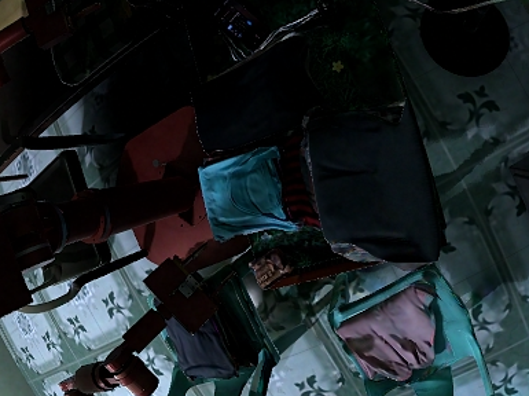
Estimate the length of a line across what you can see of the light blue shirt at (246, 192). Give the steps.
Real size ≈ 18.5 cm
Endpoints: (235, 156), (259, 230)
Size in the image = √((259 − 235)² + (230 − 156)²) = 78 px
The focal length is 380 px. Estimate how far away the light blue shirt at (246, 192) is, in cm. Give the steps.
Distance = focal length × real size / size in the image = 380 × 18.5 / 78 = 90.1 cm
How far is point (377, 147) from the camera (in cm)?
72.7
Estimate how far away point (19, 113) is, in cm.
119.4
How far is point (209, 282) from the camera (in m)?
1.10
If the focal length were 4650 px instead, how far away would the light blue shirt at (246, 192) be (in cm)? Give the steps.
Distance = focal length × real size / size in the image = 4650 × 18.5 / 78 = 1102.9 cm
